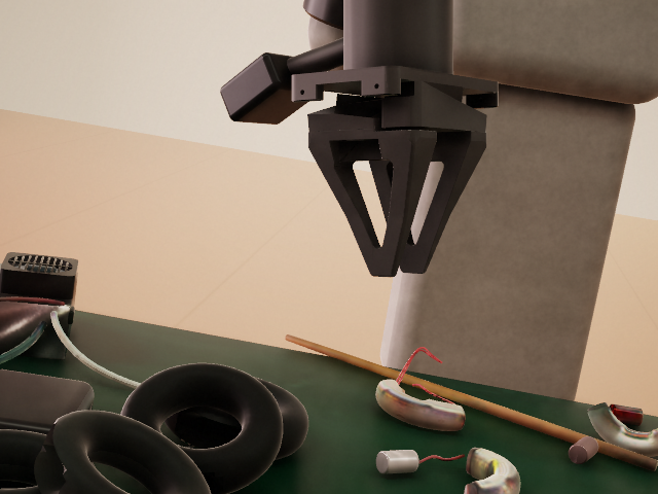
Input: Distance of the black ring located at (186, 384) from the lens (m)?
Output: 0.485 m
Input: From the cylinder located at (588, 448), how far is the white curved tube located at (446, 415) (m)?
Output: 0.077 m
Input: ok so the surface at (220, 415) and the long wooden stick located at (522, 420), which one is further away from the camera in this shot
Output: the long wooden stick located at (522, 420)
